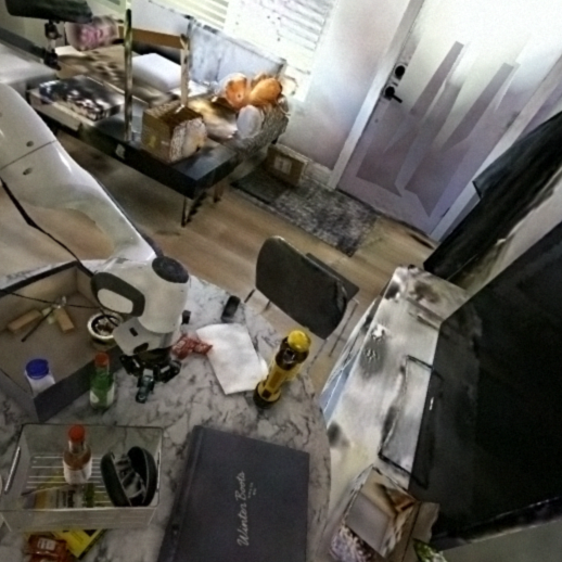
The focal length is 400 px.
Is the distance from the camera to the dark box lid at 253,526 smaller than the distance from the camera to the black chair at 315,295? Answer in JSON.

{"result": true}

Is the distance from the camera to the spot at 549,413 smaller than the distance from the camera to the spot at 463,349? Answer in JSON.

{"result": true}

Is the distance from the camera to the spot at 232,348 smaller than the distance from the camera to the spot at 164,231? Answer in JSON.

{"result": true}

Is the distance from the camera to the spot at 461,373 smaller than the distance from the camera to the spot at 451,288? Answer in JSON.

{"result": true}

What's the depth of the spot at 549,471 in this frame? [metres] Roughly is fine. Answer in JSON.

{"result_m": 0.7}

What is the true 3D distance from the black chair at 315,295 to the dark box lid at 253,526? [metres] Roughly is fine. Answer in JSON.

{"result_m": 0.9}

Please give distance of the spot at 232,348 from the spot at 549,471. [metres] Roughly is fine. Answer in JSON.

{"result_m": 0.7}

